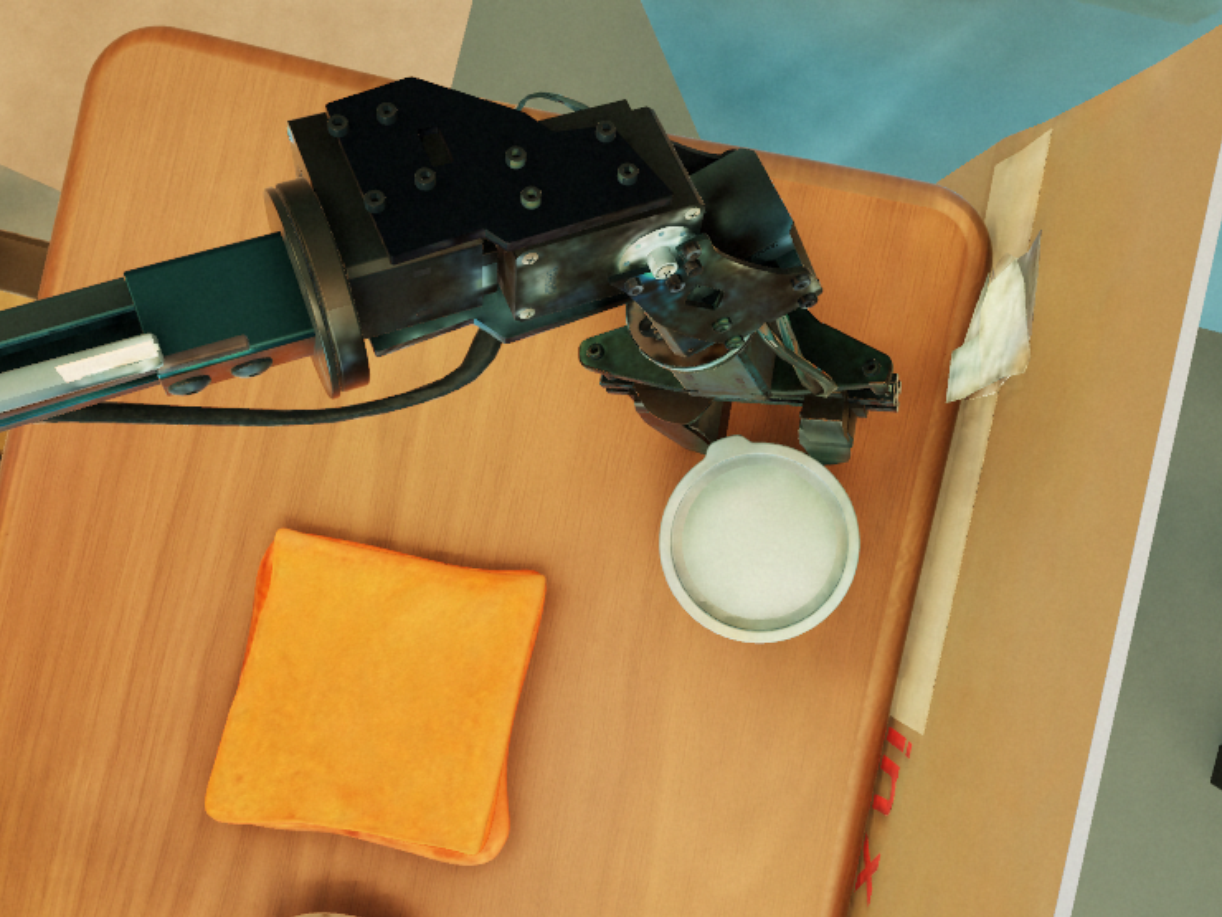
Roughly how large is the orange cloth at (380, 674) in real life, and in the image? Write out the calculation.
True size: about 10.4 cm
Endpoints: (353, 837), (401, 553)
Apparent size = sqrt((401 - 353)^2 + (837 - 553)^2) = 288 px
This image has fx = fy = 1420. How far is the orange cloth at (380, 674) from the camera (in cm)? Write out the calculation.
Depth = focal length * true size / apparent size = 1420 * 10.4 / 288 = 51.3 cm
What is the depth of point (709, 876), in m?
0.520
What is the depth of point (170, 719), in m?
0.531
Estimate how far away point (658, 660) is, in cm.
52.2
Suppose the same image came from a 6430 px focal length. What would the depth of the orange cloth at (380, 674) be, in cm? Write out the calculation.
Depth = focal length * true size / apparent size = 6430 * 10.4 / 288 = 232.2 cm
